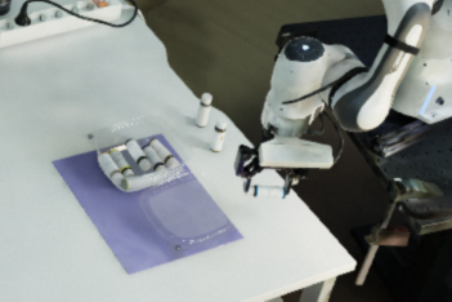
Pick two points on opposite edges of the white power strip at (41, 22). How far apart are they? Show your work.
True size ≈ 5.8 cm
Endpoints: (39, 11), (45, 35)
Size in the image = √((45 − 39)² + (35 − 11)²) = 25 px
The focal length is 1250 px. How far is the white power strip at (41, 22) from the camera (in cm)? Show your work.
Depth = focal length × true size ÷ size in the image = 1250 × 5.8 ÷ 25 = 290.0 cm
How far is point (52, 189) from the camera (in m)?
2.45
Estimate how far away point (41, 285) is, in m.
2.25
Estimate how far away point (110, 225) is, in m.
2.39
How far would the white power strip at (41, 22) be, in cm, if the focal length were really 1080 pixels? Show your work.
Depth = focal length × true size ÷ size in the image = 1080 × 5.8 ÷ 25 = 250.6 cm
